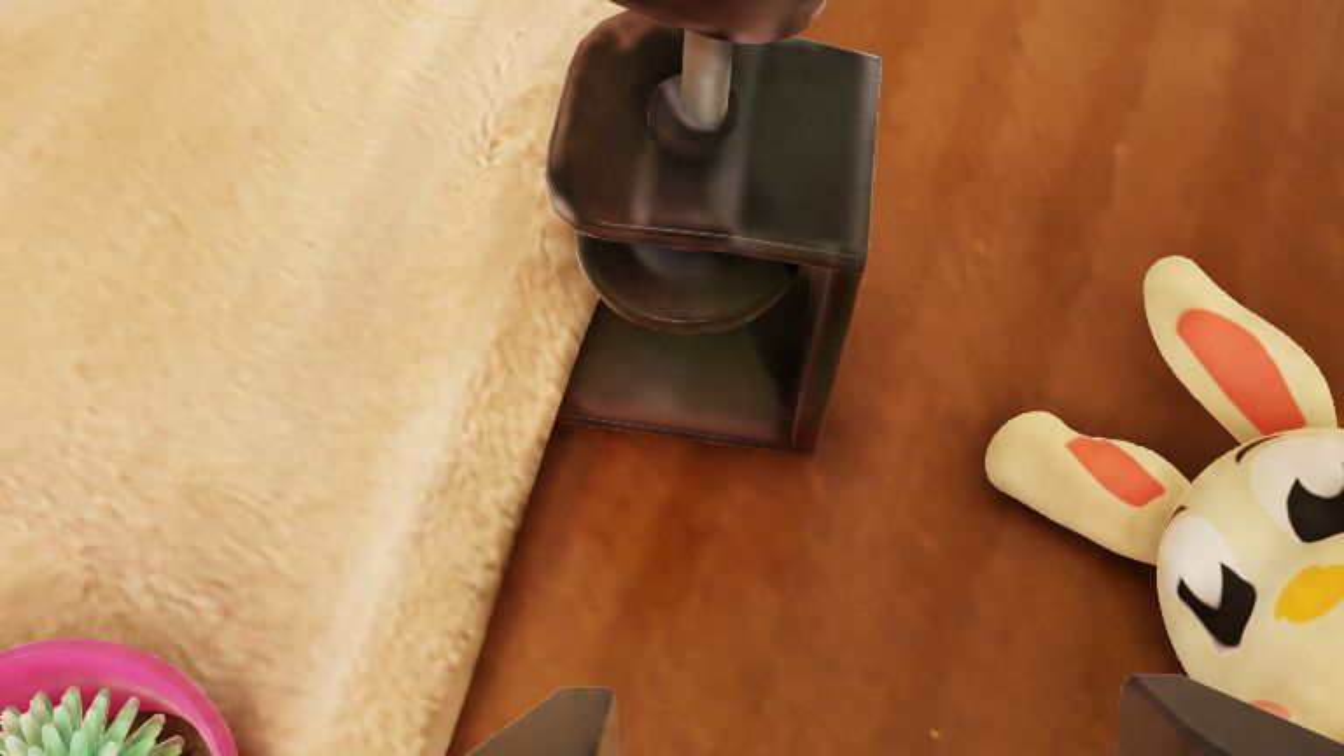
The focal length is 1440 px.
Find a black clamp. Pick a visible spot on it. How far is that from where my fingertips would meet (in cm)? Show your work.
Where the fingertips would meet: at (865, 751), depth ≈ 10.8 cm
Black clamp: at (700, 135), depth ≈ 24.2 cm
Ahead = object depth - fingertip depth = 24.2 - 10.8 = 13.4 cm
Right of the fingertips ≈ -1.0 cm
Down from the fingertips ≈ -6.9 cm
Total distance = sqrt(ahead^2 + right^2 + down^2) = sqrt(13.4^2 + (-1.0)^2 + (-6.9)^2) = 15.1 cm
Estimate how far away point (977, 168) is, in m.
0.336
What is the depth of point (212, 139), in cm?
32.4
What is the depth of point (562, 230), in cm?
29.5
